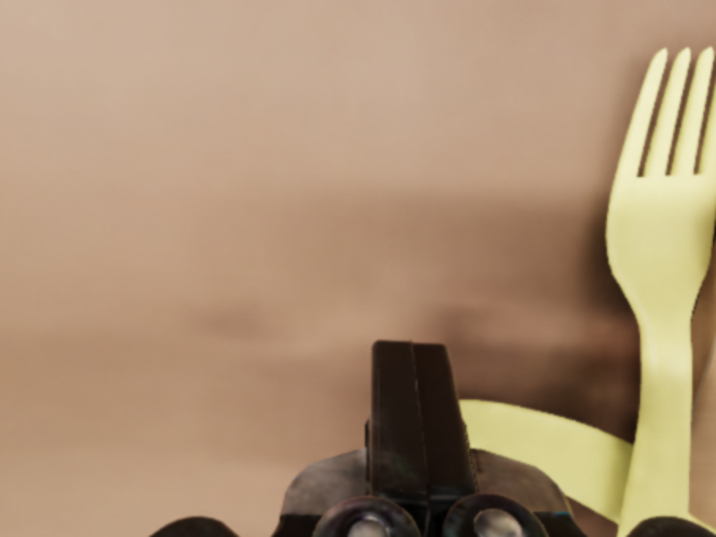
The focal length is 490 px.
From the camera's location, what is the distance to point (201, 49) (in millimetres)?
117

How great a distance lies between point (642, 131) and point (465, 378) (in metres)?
0.08

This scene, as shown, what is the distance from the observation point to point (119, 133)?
0.12 metres

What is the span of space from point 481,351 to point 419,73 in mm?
74

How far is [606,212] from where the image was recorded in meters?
0.12

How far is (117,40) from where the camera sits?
0.386ft

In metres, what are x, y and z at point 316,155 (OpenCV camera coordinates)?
(-0.010, -0.027, 0.123)

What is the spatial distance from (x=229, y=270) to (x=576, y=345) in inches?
3.84

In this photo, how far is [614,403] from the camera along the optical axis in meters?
0.14

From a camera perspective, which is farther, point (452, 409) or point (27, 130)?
point (27, 130)

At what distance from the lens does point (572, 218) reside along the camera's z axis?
0.409 feet

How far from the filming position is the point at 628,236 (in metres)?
0.12

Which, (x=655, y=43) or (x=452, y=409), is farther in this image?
(x=655, y=43)

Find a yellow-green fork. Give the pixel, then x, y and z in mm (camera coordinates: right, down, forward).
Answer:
(656, 240), at (74, -7, 120)

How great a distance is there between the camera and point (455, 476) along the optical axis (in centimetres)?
6.2

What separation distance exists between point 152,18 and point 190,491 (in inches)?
5.24

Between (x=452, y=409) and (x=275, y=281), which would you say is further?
(x=275, y=281)

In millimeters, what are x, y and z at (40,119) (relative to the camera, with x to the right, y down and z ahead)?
(-75, -35, 123)
